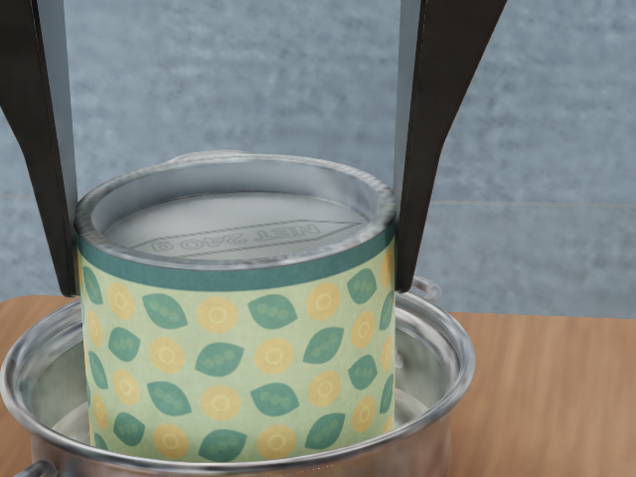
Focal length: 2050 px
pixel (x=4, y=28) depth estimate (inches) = 15
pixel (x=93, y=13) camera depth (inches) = 28
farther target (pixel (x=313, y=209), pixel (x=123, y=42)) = pixel (x=123, y=42)
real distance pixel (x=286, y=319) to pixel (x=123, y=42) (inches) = 13
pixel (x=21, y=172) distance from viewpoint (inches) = 29
